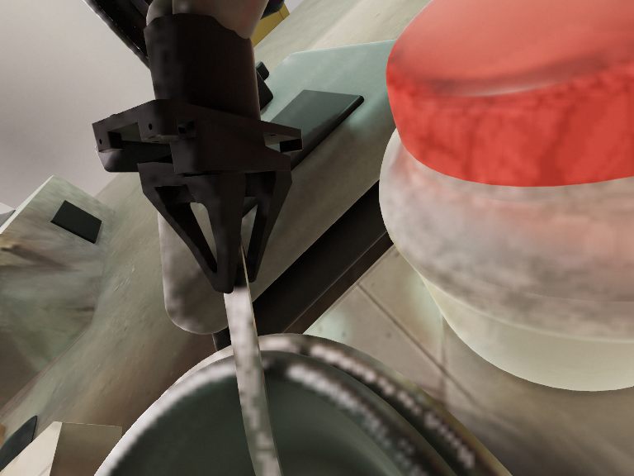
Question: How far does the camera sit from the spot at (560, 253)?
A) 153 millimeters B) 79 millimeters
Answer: B

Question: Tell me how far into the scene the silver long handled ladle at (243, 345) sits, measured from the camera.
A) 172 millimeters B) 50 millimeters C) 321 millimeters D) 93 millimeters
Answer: A

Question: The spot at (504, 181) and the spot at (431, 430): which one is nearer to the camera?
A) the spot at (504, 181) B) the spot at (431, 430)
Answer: A

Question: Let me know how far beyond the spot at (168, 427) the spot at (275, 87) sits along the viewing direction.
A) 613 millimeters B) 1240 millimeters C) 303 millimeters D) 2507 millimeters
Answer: C

